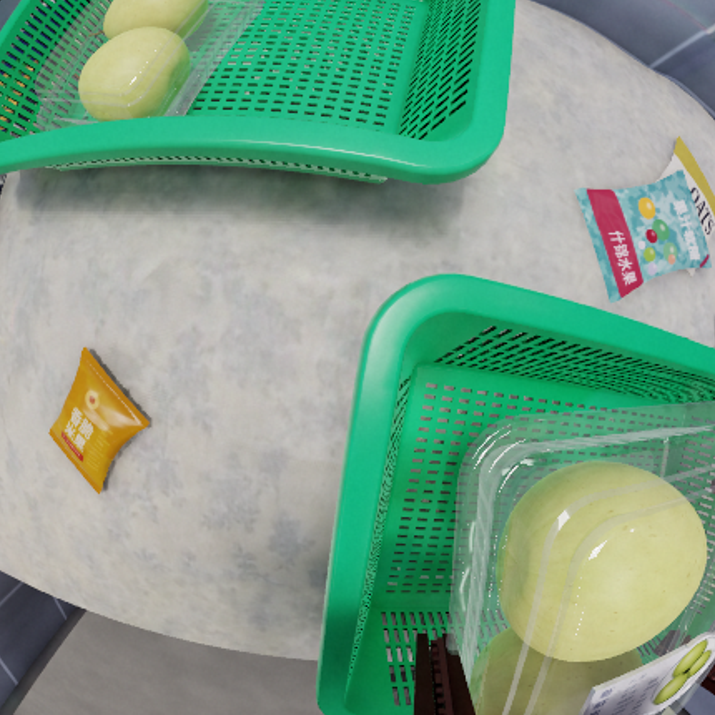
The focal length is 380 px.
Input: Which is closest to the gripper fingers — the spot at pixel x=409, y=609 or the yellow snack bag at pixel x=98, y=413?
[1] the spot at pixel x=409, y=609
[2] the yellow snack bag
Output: 1
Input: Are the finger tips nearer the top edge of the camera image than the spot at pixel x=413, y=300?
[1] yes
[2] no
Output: 2
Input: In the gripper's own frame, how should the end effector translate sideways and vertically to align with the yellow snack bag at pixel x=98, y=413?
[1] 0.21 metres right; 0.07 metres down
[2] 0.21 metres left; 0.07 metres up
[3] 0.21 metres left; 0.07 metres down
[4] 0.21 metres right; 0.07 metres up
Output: 2
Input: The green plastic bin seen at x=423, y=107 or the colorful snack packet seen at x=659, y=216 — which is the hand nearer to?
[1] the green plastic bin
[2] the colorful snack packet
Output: 1
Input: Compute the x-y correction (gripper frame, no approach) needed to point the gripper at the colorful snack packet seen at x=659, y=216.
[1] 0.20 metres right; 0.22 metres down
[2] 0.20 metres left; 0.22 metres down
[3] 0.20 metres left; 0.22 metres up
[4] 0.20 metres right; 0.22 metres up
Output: 4
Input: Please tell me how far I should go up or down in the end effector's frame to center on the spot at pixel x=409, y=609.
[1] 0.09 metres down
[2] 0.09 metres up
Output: 1
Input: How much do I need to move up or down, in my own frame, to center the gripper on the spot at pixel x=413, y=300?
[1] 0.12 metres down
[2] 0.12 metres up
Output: 2
